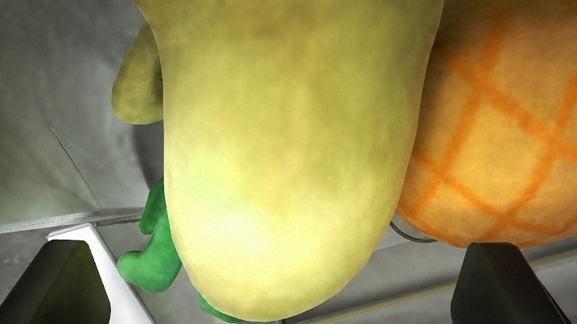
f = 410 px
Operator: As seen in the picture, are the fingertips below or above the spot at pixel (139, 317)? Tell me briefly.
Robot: The fingertips appear above the spot at pixel (139, 317) in the picture.
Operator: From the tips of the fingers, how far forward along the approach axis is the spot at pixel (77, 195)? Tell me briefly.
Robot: 4 cm or so.
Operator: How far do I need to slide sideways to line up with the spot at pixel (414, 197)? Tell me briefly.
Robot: Estimate: 3 cm to the right.
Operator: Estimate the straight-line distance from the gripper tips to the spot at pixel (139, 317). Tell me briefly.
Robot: Approximately 8 cm.
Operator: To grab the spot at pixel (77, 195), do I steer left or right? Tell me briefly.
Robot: Should be left.
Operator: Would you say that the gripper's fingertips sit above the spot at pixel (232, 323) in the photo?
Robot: Yes.
